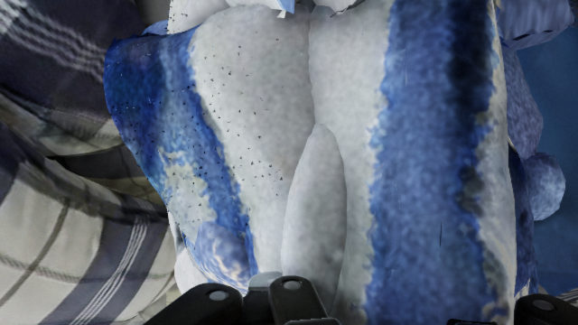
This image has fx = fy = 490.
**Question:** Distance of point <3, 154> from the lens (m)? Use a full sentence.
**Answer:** Looking through the camera, point <3, 154> is about 0.490 m away.

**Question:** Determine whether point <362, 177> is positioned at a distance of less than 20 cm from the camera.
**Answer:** yes

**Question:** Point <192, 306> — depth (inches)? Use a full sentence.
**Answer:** Measured from the camera, point <192, 306> is 4.4 in away.

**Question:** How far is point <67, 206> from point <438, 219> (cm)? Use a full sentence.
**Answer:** distance from point <67, 206> to point <438, 219> is roughly 54.5 cm

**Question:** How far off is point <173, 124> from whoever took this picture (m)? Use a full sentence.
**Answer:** Looking through the camera, point <173, 124> is about 0.165 m away.

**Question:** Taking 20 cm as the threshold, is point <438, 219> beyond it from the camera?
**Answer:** no

